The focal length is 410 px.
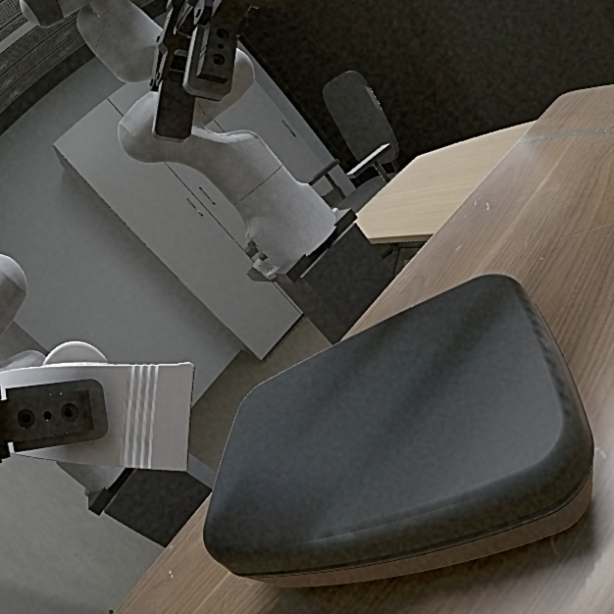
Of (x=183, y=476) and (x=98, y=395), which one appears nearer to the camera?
(x=98, y=395)

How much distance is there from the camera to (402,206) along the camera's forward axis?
135.4cm

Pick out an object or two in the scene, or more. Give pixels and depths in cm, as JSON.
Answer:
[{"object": "dark grey zip case", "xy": [466, 409], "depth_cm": 17.0}]

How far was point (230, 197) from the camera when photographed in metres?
0.668

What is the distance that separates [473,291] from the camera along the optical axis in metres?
0.230

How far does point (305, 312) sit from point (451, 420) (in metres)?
0.657

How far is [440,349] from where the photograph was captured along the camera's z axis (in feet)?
0.693

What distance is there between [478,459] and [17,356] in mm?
635

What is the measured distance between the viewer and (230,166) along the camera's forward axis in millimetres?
627

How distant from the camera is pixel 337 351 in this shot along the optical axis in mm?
279

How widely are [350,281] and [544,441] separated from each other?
59.3 cm

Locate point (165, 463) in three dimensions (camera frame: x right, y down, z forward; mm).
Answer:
(-58, 61, 151)

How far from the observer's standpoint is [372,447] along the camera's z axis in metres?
0.191

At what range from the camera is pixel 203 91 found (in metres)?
0.169

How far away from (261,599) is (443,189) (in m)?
1.256

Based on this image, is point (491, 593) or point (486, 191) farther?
point (486, 191)

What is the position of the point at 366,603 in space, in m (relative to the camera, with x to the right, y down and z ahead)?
(0.031, 0.173, 0.196)
